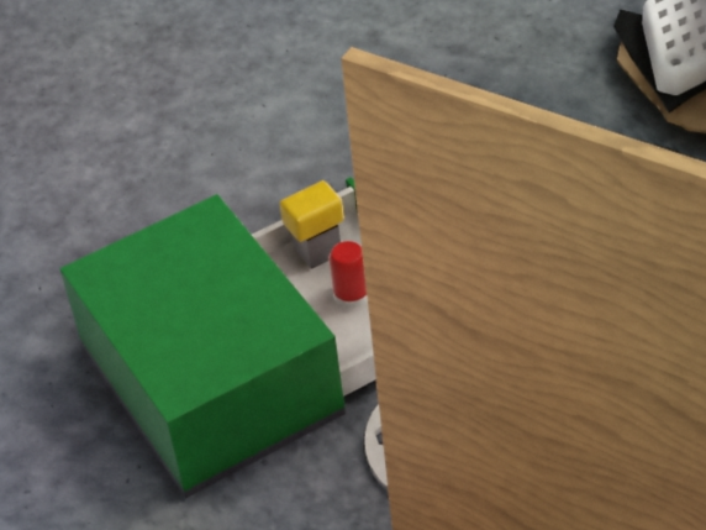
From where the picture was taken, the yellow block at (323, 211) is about seven hundred four millimetres away.
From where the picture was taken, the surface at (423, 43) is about eight hundred twenty-eight millimetres away.
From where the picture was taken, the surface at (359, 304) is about seven hundred five millimetres away.
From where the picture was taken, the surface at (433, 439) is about five hundred eighteen millimetres away.
